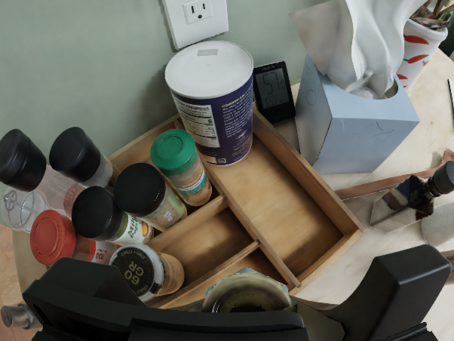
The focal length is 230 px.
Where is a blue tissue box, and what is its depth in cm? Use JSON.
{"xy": [329, 119], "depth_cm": 20.5}
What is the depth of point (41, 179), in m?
0.167
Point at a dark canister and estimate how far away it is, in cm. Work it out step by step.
Position in the image: (218, 124)
Edges: (175, 103), (252, 103)
Size in the image = 252 - 175 = 77 px
Actual size ~ 8.0 cm
Depth = focal length * actual size / size in the image = 230 * 8.0 / 77 = 23.9 cm
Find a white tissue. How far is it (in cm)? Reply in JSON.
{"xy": [369, 18], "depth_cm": 15.5}
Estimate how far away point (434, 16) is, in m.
0.232
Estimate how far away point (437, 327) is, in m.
0.187
